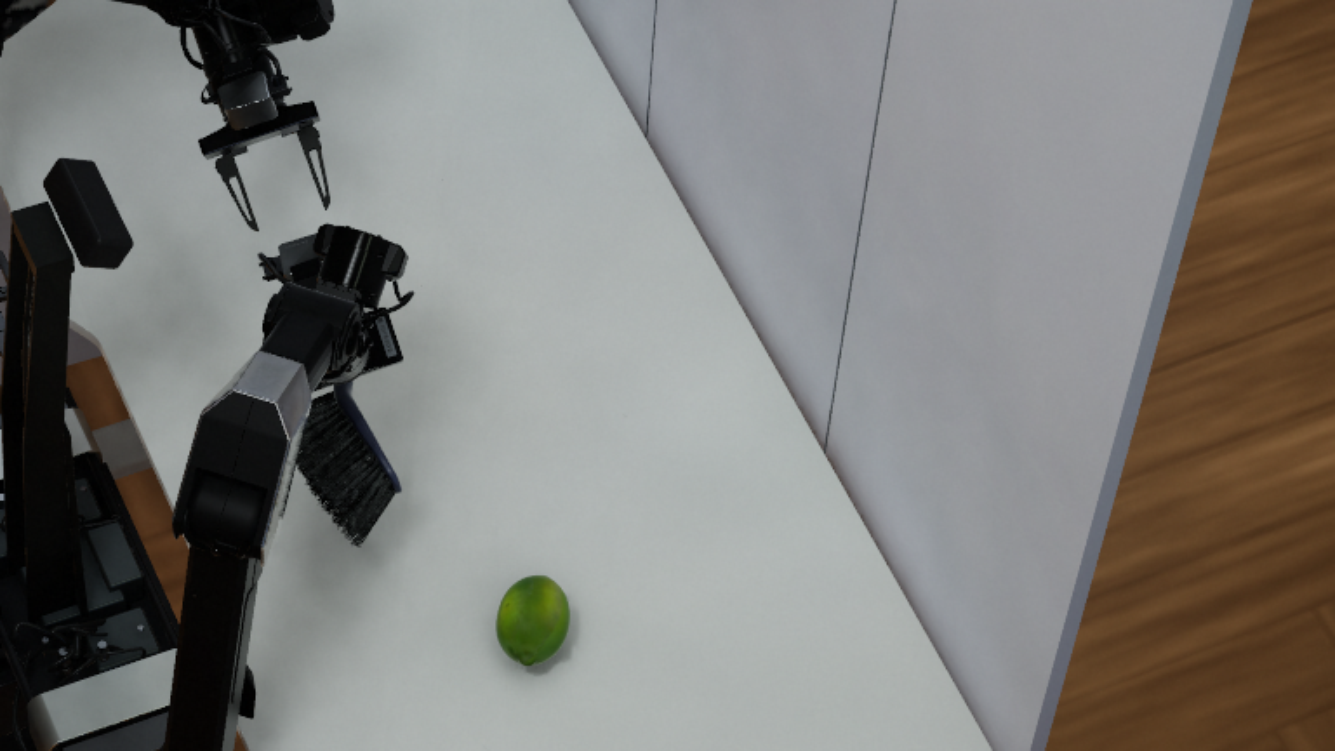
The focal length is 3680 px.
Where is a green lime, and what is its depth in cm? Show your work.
Pixel: (544, 611)
Edges: (532, 575), (532, 665)
Apparent span = 665 - 575 = 90 px
Actual span ≈ 8.0 cm
Distance = focal length * actual span / apparent span = 3680 * 8.0 / 90 = 327.1 cm
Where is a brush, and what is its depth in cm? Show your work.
Pixel: (348, 475)
Edges: (307, 485), (382, 450)
Apparent span = sqrt((382 - 307)^2 + (485 - 450)^2) = 83 px
Actual span ≈ 7.1 cm
Distance = focal length * actual span / apparent span = 3680 * 7.1 / 83 = 314.8 cm
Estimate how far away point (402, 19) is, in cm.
366.3
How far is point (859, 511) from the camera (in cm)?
337.6
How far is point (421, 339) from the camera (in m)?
3.440
